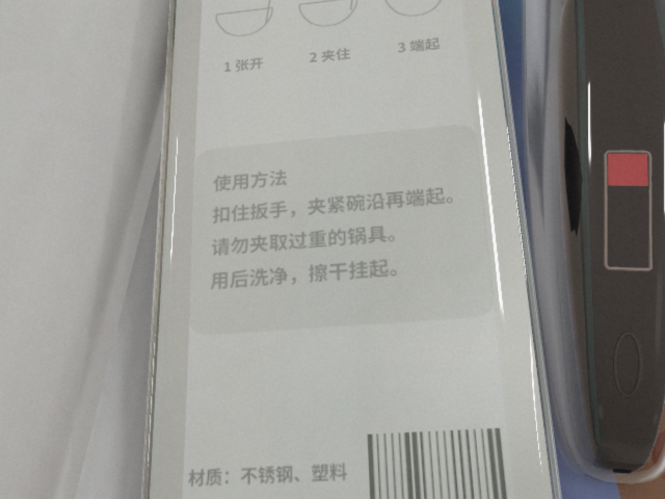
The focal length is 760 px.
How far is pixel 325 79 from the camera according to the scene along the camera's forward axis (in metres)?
0.162

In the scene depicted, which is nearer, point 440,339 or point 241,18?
point 440,339

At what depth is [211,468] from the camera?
13.7 centimetres

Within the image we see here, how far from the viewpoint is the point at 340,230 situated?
0.149 metres

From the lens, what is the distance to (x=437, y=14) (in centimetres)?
16.3

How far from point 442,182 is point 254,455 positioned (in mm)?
63

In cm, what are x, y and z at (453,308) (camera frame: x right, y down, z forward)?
(2.2, 1.1, 14.1)

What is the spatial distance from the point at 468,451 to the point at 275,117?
77 mm

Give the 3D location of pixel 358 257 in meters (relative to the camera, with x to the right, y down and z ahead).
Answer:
(0.005, 0.002, 0.147)

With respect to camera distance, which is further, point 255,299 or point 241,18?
point 241,18

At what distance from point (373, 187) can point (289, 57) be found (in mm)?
37

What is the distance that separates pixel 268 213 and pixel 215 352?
0.030 metres

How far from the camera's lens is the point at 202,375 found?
143 mm

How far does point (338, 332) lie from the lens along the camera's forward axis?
0.142m

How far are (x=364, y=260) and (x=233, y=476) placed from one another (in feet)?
0.152

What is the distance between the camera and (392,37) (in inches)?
6.42

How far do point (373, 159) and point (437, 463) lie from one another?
6.0 centimetres

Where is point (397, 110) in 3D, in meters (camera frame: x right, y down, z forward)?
(0.013, -0.028, 0.157)

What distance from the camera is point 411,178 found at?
0.151m

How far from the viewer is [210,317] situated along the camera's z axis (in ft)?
0.482
